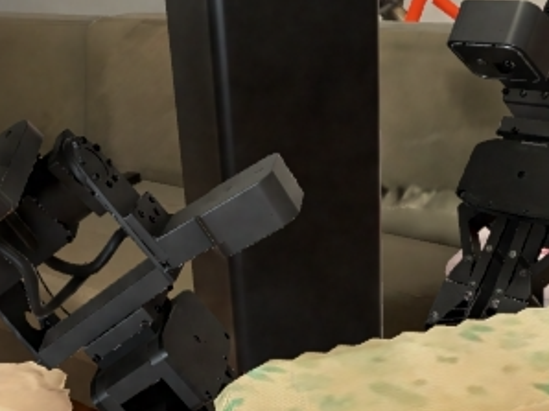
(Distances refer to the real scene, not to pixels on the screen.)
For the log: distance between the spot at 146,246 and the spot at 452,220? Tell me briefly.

About 124.9 cm apart.

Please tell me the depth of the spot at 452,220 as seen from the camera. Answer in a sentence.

I'd estimate 163.1 cm.

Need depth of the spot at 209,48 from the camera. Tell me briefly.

Maybe 69.2 cm.

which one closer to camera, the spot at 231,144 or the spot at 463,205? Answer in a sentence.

The spot at 463,205 is nearer the lens.

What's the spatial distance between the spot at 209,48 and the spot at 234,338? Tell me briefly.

Just about 25.9 cm.

